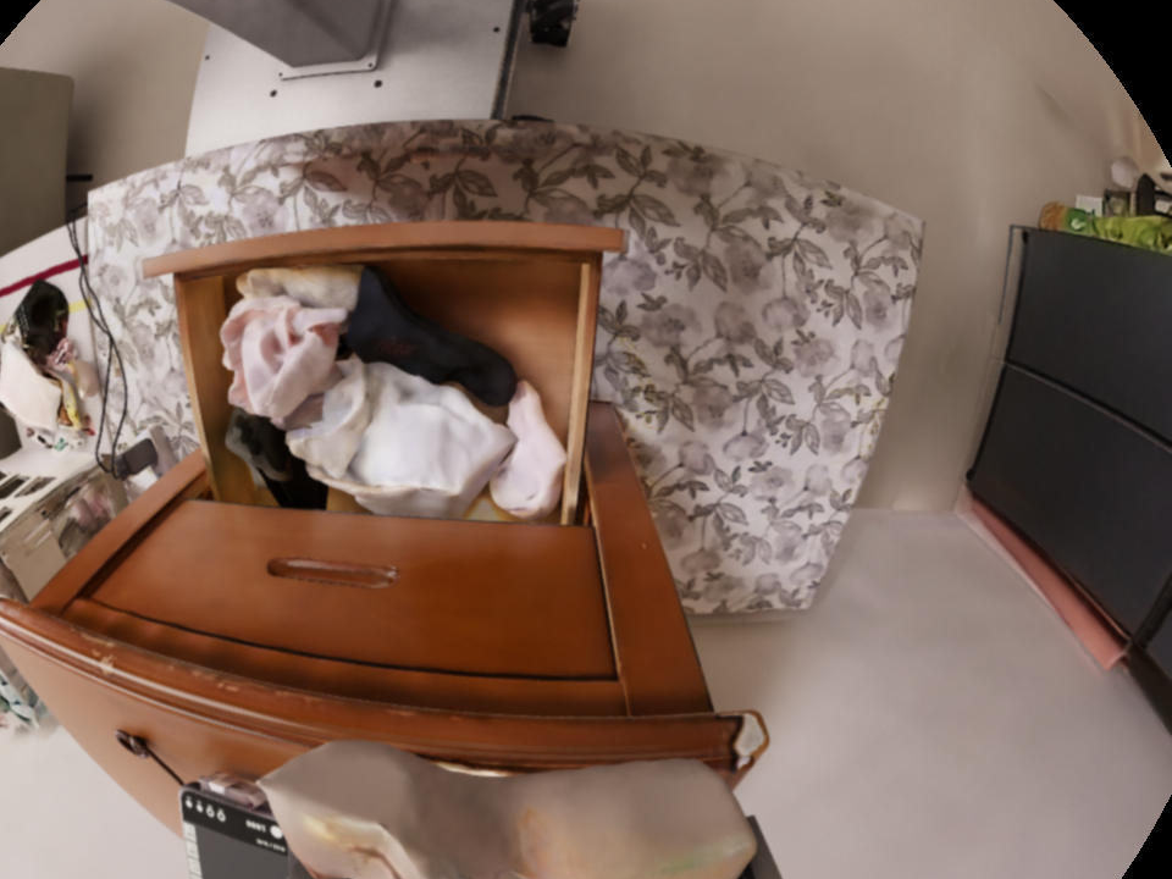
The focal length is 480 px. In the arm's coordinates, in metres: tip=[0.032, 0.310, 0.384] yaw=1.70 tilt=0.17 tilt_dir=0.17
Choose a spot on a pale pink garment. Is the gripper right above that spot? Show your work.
Pale pink garment: pixel (528, 495)
Spot straight below the gripper: (541, 381)
Error right in the image: about -0.012 m
Error up in the image: about -0.089 m
Image right, in the arm's axes = (cos(yaw), sin(yaw)) = (cos(1.70), sin(1.70)) = (-0.129, 0.992)
Image up, in the arm's axes = (-sin(yaw), cos(yaw)) = (-0.992, -0.129)
Move = error right * image right + error up * image up = -0.012 * (-0.129, 0.992) + (-0.089) * (-0.992, -0.129) = (0.090, 0.000) m
Target = tip + move = (0.032, 0.310) + (0.090, 0.000) = (0.122, 0.310) m
Length of the move = sqrt(0.090^2 + 0.000^2) = 0.090 m
Lined up (within 0.02 m)? 0.090 >= 0.02, so no
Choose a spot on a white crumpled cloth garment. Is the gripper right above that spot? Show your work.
White crumpled cloth garment: pixel (308, 442)
Spot straight below the gripper: (541, 381)
Error right in the image: about -0.193 m
Error up in the image: about -0.022 m
Image right, in the arm's axes = (cos(yaw), sin(yaw)) = (cos(1.70), sin(1.70)) = (-0.129, 0.992)
Image up, in the arm's axes = (-sin(yaw), cos(yaw)) = (-0.992, -0.129)
Move = error right * image right + error up * image up = -0.193 * (-0.129, 0.992) + (-0.022) * (-0.992, -0.129) = (0.047, -0.189) m
Target = tip + move = (0.032, 0.310) + (0.047, -0.189) = (0.079, 0.121) m
Length of the move = sqrt(0.047^2 + (-0.189)^2) = 0.195 m
Lined up (within 0.02 m)? 0.195 >= 0.02, so no
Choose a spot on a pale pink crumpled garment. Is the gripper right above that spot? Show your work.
Pale pink crumpled garment: pixel (272, 331)
Spot straight below the gripper: (541, 381)
Error right in the image: about -0.214 m
Error up in the image: about 0.072 m
Image right, in the arm's axes = (cos(yaw), sin(yaw)) = (cos(1.70), sin(1.70)) = (-0.129, 0.992)
Image up, in the arm's axes = (-sin(yaw), cos(yaw)) = (-0.992, -0.129)
Move = error right * image right + error up * image up = -0.214 * (-0.129, 0.992) + 0.072 * (-0.992, -0.129) = (-0.044, -0.222) m
Target = tip + move = (0.032, 0.310) + (-0.044, -0.222) = (-0.012, 0.088) m
Length of the move = sqrt((-0.044)^2 + (-0.222)^2) = 0.226 m
Lined up (within 0.02 m)? 0.226 >= 0.02, so no
